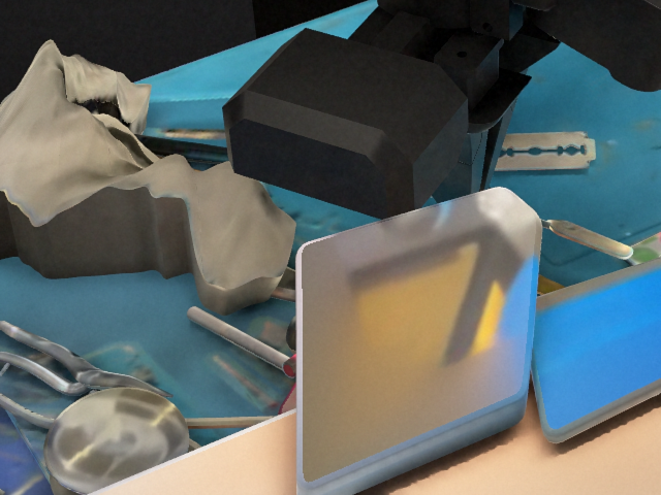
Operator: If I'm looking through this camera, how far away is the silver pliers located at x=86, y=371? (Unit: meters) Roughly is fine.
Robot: 0.64
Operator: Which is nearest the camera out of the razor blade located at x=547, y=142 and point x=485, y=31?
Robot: point x=485, y=31
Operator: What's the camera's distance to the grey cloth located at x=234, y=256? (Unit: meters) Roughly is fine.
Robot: 0.66
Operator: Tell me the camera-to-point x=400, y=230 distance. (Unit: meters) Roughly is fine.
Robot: 0.47
